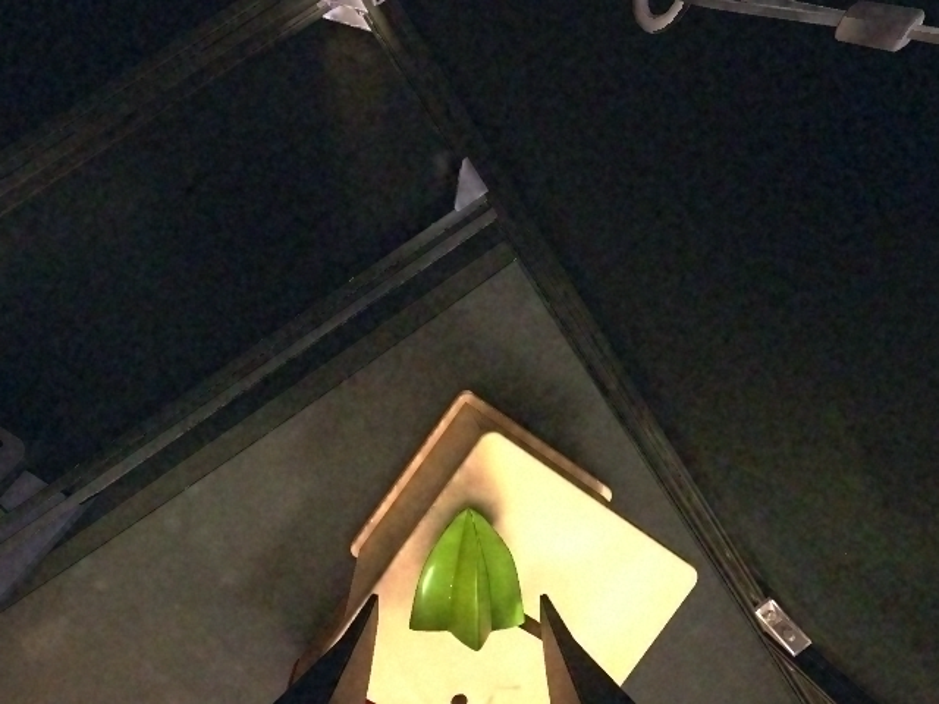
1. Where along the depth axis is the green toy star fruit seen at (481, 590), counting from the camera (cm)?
16.4
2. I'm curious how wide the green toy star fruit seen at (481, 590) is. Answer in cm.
4.5
